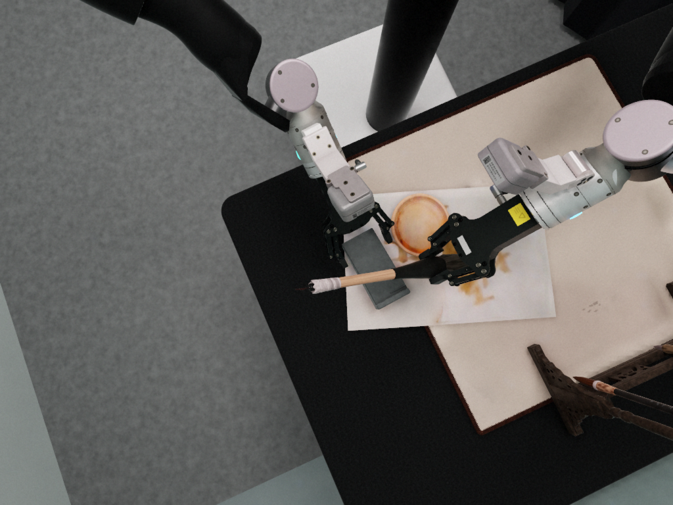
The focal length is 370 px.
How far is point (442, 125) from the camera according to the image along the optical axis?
0.668 metres

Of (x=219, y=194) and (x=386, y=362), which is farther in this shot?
(x=219, y=194)

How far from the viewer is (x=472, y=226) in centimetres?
46.5

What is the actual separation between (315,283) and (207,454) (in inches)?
46.36

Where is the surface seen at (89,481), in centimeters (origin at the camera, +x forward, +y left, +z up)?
(129.1, 85.6, -79.3)

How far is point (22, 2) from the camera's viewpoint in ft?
5.051

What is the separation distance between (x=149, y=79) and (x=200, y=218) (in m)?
0.613

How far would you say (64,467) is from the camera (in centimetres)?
129.8

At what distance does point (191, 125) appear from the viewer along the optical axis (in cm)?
146.1

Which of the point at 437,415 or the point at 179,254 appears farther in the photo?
the point at 179,254

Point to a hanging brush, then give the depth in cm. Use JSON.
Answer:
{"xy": [659, 407], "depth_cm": 41.3}

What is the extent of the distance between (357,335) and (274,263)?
186 mm

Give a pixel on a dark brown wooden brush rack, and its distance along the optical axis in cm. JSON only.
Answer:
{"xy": [572, 393], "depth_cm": 53.5}

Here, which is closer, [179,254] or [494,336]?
[494,336]

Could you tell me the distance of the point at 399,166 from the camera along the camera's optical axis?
65.8 centimetres

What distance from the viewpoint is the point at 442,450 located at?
59.8 cm

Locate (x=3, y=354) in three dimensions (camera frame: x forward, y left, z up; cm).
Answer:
(127.8, 114.0, -34.8)

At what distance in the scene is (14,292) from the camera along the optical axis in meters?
1.381

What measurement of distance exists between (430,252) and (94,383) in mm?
1376
